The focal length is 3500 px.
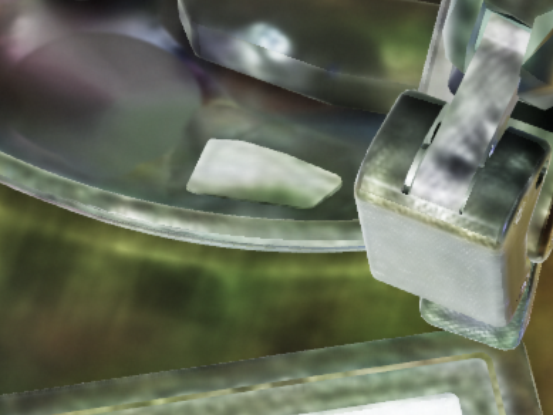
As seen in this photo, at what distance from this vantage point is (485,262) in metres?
0.60

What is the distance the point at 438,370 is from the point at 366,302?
5.2 cm

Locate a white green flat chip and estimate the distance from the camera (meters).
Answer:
[242, 162], 0.854 meters

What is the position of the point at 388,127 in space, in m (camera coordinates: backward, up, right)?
(-0.596, 0.014, 0.019)

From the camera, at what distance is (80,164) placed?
85.0cm

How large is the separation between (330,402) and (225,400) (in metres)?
0.02

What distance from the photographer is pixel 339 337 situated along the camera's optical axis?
0.84 m

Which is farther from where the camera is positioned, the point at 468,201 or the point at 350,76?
the point at 350,76

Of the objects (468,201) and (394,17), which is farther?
(394,17)

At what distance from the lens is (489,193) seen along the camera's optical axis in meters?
0.59

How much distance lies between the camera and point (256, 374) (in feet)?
2.62

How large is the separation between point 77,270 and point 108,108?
0.04 meters

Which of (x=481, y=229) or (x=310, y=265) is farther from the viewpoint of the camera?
(x=310, y=265)

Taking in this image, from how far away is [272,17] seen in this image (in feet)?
2.87

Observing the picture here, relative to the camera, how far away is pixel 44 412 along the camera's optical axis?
79.3 cm

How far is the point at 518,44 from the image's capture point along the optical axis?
1.961 feet

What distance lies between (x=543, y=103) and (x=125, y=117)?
260mm

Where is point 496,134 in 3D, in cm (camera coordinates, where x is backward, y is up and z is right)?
(-59.9, 1.3, 3.8)
